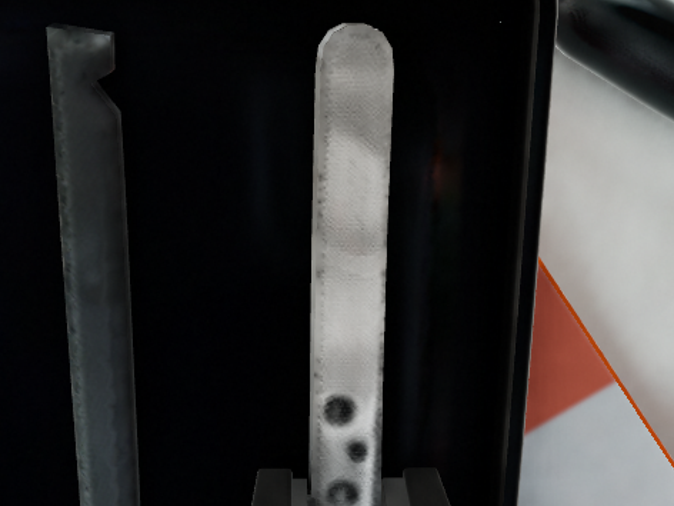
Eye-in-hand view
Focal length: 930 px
Tell me the distance between the camera and the silver tweezers near (354, 406). A rough figure will do. Answer in a sentence.
From the lens, the silver tweezers near (354, 406) are about 12 centimetres away.
Of point (302, 423) and the dark grey spudger near (79, 145), which one is farther from the camera? Answer in a sentence.
Between the dark grey spudger near (79, 145) and point (302, 423), the greater distance from the camera belongs to point (302, 423).
Which object, point (29, 32) or point (573, 482), has more distance to the camera? Answer in a sentence.
Of point (29, 32) and point (573, 482), the more distant from the viewpoint is point (573, 482).
In this picture, how far from the camera is point (176, 86)? A rough figure will do. Tell me briefly.
The camera is separated from point (176, 86) by 11 centimetres.
How far does the silver tweezers near (354, 406) sit from the dark grey spudger near (79, 145)? A rough figure will do. Answer in a sentence.
The distance from the dark grey spudger near (79, 145) to the silver tweezers near (354, 406) is 5 centimetres.
Point (330, 185): more than 20 centimetres from the lens or not? Return a boolean.
false
Estimate the camera's range to point (322, 260). A rough figure will do. Tell me briefly.
The depth of point (322, 260) is 11 centimetres.
What's the range from the camera to point (39, 195)? A rough figure will do. Answer in a sentence.
The estimated depth of point (39, 195) from the camera is 12 centimetres.
